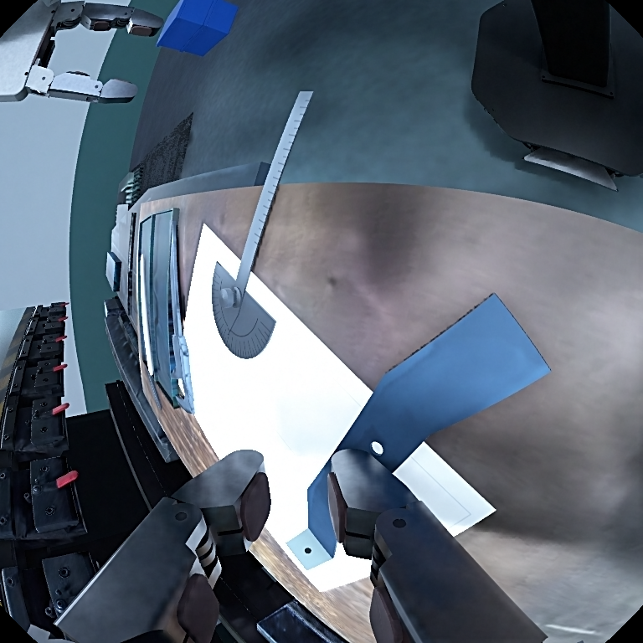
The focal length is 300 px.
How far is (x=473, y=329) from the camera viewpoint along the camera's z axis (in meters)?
0.101

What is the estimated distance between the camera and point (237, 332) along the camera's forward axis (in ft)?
0.713

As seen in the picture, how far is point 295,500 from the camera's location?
198 mm

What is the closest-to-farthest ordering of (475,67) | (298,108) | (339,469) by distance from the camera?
1. (339,469)
2. (298,108)
3. (475,67)

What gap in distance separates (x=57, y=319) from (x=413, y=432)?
1.308 meters

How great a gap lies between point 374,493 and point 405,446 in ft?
0.094

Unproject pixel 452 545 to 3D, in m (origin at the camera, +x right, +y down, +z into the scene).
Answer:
(0.043, 0.074, 0.071)

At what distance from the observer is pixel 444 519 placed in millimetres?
114

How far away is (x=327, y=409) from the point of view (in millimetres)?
162

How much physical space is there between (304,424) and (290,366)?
3.8cm

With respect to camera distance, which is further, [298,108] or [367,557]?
[298,108]

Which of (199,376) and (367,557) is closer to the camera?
(367,557)

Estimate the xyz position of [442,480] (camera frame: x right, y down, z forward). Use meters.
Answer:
(0.056, 0.073, 0.115)

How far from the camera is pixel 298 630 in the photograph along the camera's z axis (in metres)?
0.209

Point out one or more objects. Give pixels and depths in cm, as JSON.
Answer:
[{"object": "protractor", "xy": [238, 336], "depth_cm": 21.7}, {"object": "vernier caliper", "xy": [180, 371], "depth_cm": 31.6}, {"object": "white stick", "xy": [146, 340], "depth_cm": 43.1}, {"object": "blue bent metal strip", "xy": [502, 351], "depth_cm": 9.3}]

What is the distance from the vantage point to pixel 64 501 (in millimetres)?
271

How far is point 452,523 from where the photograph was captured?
111mm

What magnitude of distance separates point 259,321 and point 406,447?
0.122 meters
